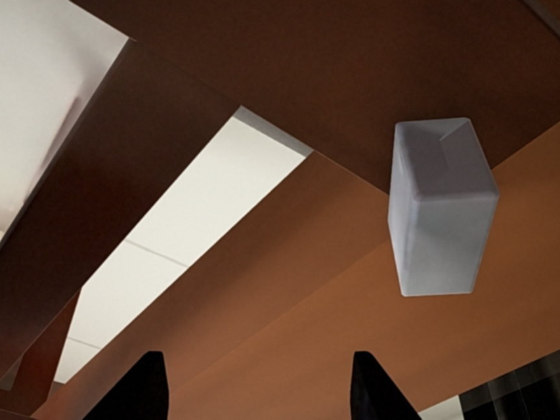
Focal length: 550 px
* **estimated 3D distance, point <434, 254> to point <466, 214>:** 13 millimeters
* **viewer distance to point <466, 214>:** 107 millimeters
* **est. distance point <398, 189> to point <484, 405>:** 500 millimeters
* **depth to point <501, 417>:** 508 millimeters
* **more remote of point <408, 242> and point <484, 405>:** point <484, 405>
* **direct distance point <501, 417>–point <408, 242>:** 471 millimeters
